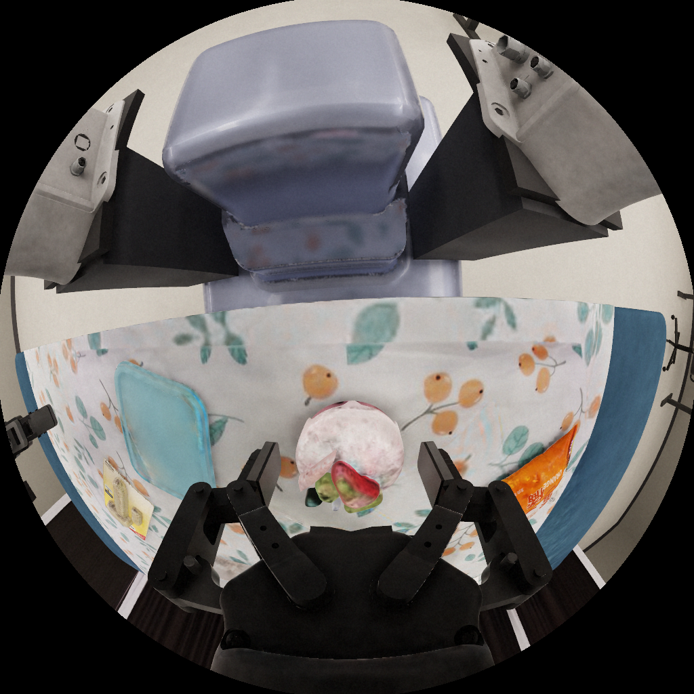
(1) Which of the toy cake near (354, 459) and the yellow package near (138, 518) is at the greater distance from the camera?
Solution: Farther: the yellow package
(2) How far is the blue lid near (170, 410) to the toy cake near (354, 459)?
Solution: It's about 5.9 inches.
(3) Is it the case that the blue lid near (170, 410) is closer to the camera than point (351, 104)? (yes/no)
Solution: No.
